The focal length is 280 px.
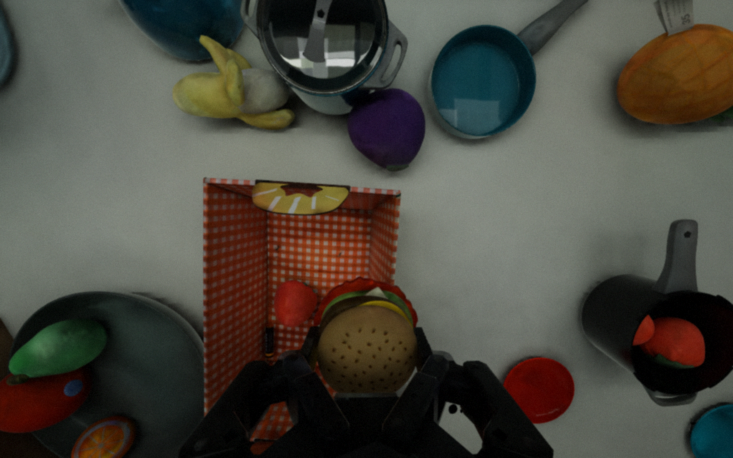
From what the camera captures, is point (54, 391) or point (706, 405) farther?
point (706, 405)

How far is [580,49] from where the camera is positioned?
12.72 inches

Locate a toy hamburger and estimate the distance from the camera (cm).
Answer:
(360, 314), 17.6 cm

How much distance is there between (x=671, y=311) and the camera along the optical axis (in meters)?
0.350

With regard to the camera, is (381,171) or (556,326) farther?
(556,326)

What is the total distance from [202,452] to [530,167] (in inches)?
15.23

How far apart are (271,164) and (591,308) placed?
0.431m

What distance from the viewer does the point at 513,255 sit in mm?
358

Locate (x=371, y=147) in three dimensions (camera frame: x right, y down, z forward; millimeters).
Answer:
(5, -83, 287)

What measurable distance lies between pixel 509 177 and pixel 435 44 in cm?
18.0

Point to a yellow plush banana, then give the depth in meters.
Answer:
(255, 91), 0.282 meters

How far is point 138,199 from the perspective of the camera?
1.148 feet

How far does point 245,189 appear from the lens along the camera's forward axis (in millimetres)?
268

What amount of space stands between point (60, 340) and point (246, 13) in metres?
0.394

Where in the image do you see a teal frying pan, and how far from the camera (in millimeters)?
[470,70], 324 millimeters

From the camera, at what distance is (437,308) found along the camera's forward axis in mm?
368

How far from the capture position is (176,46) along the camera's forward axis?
29.7cm

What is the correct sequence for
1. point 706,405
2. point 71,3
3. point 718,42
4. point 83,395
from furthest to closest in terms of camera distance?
1. point 706,405
2. point 83,395
3. point 71,3
4. point 718,42

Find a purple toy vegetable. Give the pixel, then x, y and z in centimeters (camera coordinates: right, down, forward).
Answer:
[384, 114], at (1.7, -11.1, 27.2)

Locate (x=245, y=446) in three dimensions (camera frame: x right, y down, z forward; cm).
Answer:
(-4.7, 8.5, 10.9)

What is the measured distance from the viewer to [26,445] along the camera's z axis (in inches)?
13.84
